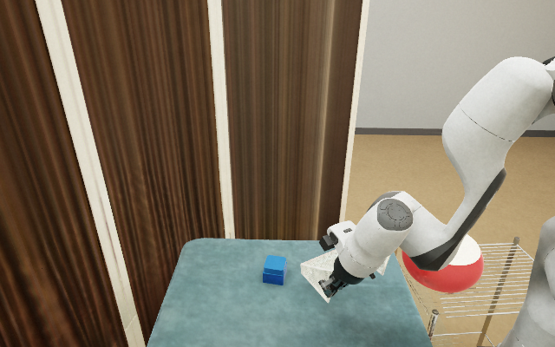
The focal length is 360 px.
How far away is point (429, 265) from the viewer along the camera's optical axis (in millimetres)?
711

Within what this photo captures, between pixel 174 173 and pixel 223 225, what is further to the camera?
pixel 223 225

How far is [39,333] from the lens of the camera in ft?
3.422

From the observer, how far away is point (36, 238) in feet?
3.098

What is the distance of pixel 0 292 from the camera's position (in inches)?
36.74

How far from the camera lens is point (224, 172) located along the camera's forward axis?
1.408 m

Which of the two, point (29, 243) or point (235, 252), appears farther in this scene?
point (235, 252)

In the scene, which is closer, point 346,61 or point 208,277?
point 208,277

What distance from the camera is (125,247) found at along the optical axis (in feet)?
3.716

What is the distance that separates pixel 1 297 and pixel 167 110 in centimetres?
66.2

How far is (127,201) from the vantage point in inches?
42.99

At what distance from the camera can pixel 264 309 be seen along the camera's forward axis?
1000mm

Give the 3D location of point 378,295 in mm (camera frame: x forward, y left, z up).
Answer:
(1049, -291, -351)

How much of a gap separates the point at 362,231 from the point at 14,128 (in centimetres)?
80.1

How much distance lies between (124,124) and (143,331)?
30.05 inches

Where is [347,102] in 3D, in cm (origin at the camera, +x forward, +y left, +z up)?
(144.5, -27.7, 28.0)

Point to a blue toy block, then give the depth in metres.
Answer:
(277, 265), 1.074 metres

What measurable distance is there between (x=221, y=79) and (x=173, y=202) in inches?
17.83
